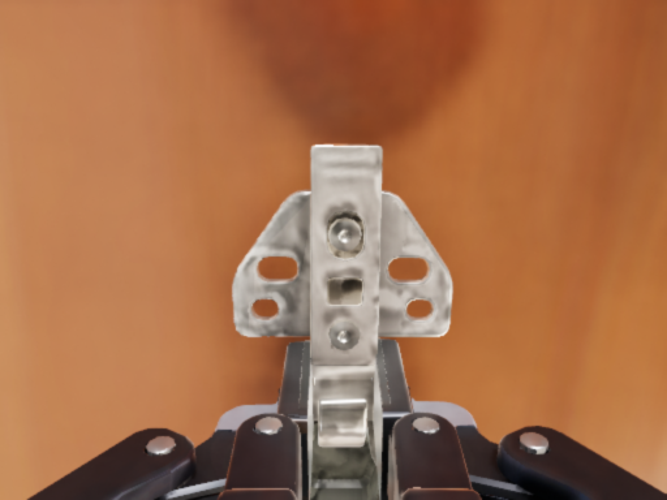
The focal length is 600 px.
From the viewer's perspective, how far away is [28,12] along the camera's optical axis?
0.17 metres

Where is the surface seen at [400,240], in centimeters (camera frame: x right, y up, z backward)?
(1.7, 0.2, -15.1)

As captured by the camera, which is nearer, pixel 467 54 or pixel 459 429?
pixel 459 429

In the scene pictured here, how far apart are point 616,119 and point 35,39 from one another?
16.9cm

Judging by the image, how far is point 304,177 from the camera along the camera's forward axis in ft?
0.60

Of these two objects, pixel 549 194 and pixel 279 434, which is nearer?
pixel 279 434

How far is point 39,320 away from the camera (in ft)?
0.65

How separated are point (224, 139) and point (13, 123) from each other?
6.3 cm

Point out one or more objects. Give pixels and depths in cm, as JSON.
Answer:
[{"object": "silver cabinet hinge", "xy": [319, 306], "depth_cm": 14.1}]

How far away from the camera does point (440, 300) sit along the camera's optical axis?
154mm

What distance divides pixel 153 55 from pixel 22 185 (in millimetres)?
58

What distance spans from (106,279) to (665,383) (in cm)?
18.6

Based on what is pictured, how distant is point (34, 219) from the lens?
0.19 metres

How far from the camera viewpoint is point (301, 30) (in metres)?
0.17

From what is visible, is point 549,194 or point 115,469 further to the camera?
point 549,194

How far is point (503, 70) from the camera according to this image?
17.2cm

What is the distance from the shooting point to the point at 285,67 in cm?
17.3

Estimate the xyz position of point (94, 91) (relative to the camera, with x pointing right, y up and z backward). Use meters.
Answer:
(-0.070, 0.046, -0.176)
